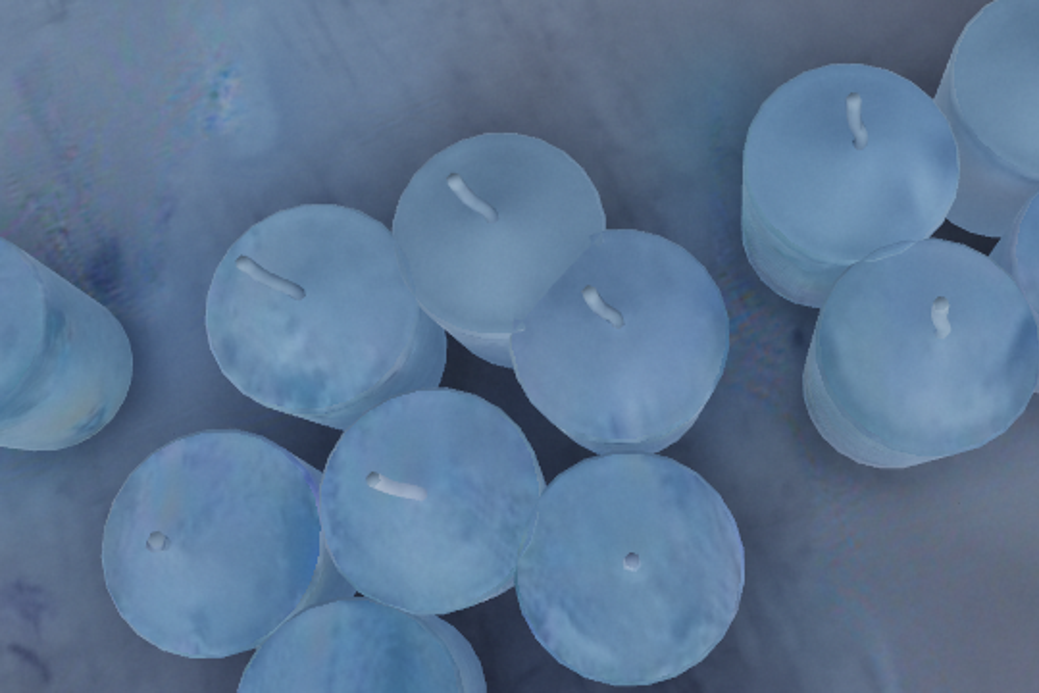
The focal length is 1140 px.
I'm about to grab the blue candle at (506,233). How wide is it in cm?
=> Approximately 3.3 cm
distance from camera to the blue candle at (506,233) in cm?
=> Approximately 19.4 cm
